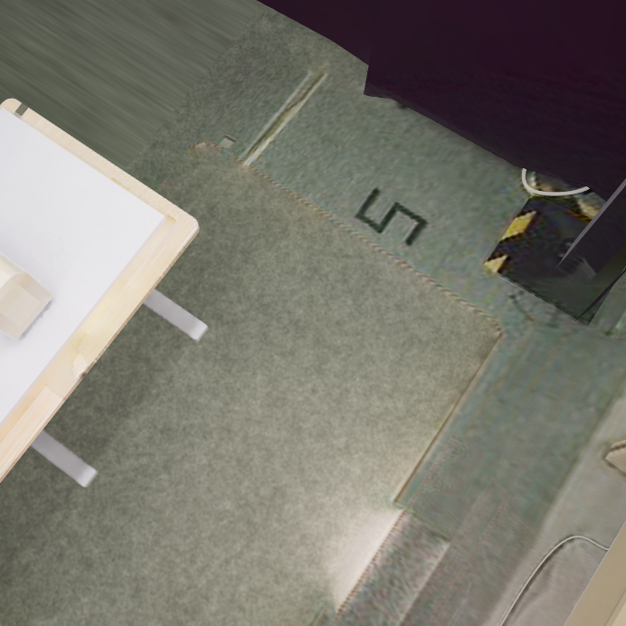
The point at x=0, y=284 has a depth from the camera of 4.8 feet.
For the point at x=66, y=451 versus the point at x=41, y=293, closer to the camera is the point at x=41, y=293.
Weighing the point at x=175, y=314 against the point at x=0, y=306 for camera distance, the nearer is the point at x=0, y=306.
The camera depth at the point at x=196, y=328 is 7.6 feet.
The distance between the camera and the point at x=167, y=303 comes out to 7.7 feet.
Straight-line distance, the point at x=41, y=293 to the point at x=196, y=328: 2.5 feet.
